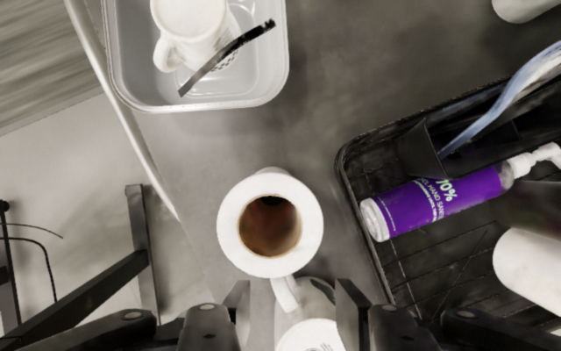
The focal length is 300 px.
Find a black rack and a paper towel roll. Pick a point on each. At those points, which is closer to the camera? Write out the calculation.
Black rack: pixel (366, 140), depth: about 29.1 cm
Paper towel roll: pixel (282, 230), depth: about 24.0 cm
Comparison: 24.0 < 29.1
Closer to the camera: paper towel roll
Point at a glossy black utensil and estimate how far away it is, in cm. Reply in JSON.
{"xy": [232, 44], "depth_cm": 31.6}
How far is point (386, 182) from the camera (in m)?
0.373
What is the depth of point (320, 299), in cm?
32.6
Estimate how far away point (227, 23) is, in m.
0.304
